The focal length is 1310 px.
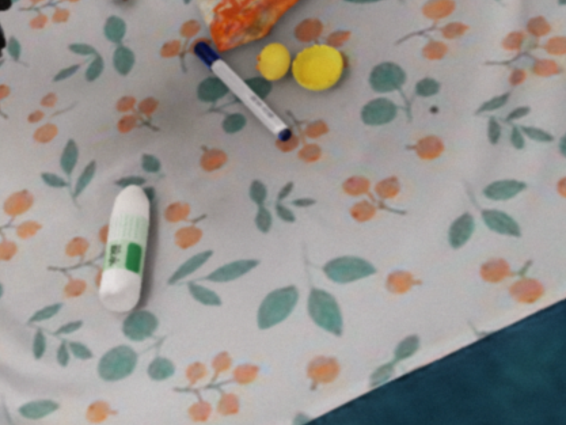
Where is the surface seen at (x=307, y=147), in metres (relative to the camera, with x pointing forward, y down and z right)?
(1.208, -0.060, 0.022)

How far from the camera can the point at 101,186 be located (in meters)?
1.230

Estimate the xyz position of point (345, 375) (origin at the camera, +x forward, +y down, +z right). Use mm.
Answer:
(1084, 133, 51)

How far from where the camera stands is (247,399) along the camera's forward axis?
1.089 m

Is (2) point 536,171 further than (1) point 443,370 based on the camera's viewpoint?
Yes

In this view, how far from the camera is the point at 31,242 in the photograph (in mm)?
1213

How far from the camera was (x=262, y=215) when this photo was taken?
1.179m

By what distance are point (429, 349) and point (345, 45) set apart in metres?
0.331

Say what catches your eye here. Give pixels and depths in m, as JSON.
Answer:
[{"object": "yellow scalloped bowl", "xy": [311, 68], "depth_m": 1.252}]

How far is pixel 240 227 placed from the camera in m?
1.177

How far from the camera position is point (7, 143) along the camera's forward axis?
4.200ft

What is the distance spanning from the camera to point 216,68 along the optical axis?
1.261 meters

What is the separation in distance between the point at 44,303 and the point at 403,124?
1.197 feet

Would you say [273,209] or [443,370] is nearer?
[443,370]

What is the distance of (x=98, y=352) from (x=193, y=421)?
0.112 metres

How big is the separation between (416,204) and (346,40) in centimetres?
20.0

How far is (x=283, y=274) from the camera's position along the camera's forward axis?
3.752 ft
